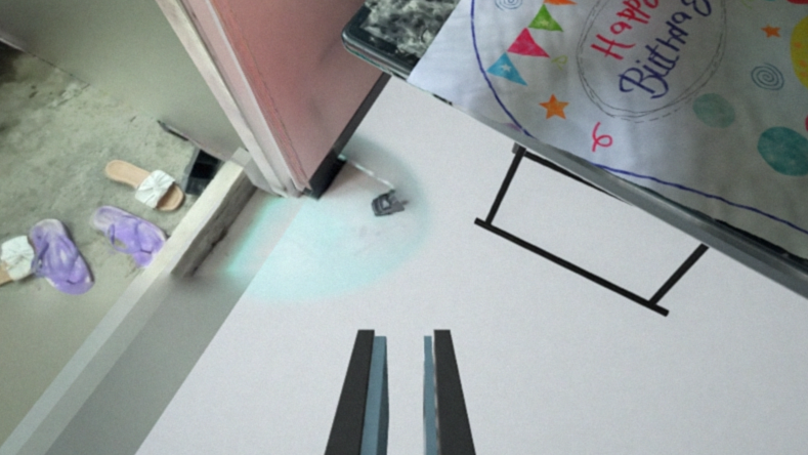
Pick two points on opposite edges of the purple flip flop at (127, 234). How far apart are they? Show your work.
True span ≈ 10.4 cm
Opposite edges: (119, 252), (137, 216)
Span in pixels = √((137 − 119)² + (252 − 216)²) = 40 px
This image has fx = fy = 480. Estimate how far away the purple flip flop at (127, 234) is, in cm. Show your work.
Depth = focal length × true span / span in pixels = 480 × 10.4 / 40 = 124.8 cm
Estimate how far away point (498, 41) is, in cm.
74.2
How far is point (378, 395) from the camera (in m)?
0.102
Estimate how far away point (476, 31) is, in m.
0.750
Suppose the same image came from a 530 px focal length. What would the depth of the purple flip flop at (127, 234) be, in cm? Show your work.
Depth = focal length × true span / span in pixels = 530 × 10.4 / 40 = 137.8 cm
